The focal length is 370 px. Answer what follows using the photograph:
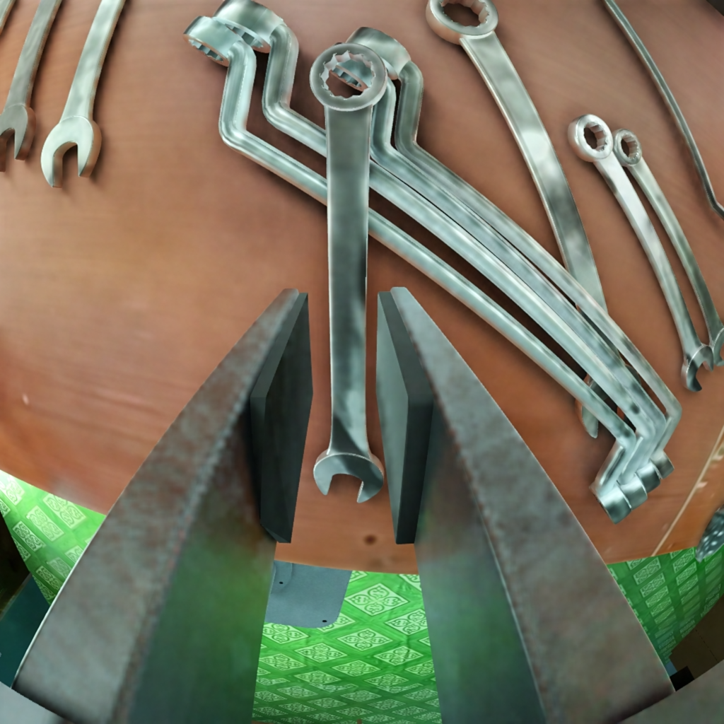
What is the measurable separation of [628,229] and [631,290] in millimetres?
25

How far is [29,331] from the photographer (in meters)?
0.12

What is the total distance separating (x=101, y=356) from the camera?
0.12 m

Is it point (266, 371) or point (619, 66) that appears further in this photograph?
point (619, 66)

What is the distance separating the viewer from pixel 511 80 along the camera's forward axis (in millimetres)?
92

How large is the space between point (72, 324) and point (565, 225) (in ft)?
0.62

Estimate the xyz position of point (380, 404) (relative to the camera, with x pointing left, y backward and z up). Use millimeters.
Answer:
(-4, -87, -10)

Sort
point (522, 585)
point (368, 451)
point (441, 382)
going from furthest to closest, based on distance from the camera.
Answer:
1. point (368, 451)
2. point (441, 382)
3. point (522, 585)

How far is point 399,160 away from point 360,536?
0.15 m

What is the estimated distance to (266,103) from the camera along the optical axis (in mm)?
86

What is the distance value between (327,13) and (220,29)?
0.04 meters

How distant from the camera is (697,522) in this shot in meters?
0.17

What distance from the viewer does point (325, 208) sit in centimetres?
11.1

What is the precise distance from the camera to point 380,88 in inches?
2.95

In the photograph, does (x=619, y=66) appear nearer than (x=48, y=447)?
Yes

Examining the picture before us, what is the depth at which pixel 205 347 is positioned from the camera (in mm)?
124

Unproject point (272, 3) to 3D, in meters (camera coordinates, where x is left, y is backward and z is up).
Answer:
(0.031, -0.085, 0.126)

